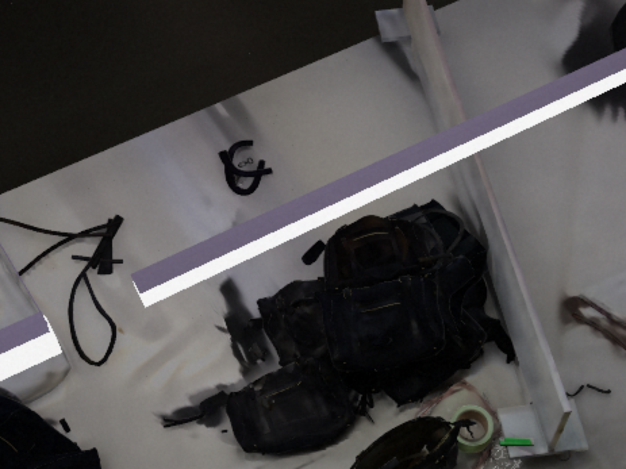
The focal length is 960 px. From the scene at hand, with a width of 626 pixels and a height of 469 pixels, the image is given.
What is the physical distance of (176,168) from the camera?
10.069 feet

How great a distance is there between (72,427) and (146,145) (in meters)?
0.977

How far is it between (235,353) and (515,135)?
114.7 centimetres

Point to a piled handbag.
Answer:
[308,334]

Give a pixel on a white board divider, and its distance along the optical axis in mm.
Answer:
(527, 341), 2403 mm

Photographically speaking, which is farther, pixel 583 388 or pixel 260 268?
pixel 260 268

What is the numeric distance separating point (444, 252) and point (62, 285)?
3.688 ft

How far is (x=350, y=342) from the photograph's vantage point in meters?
2.484

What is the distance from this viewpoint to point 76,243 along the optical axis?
9.601ft

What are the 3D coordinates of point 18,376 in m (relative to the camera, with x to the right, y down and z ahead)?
(-0.799, 0.385, 2.632)

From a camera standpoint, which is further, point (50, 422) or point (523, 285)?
point (50, 422)

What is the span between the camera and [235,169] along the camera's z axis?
3.020 metres

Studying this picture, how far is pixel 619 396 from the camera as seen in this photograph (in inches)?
99.92

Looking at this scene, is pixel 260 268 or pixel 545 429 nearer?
pixel 545 429

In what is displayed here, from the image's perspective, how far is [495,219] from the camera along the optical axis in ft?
8.254

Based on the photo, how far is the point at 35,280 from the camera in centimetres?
286.1

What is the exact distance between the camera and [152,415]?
259.4 centimetres

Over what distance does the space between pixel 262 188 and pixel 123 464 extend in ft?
3.109

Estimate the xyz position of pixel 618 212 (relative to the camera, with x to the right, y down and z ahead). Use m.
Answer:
(0.925, -0.065, 2.867)
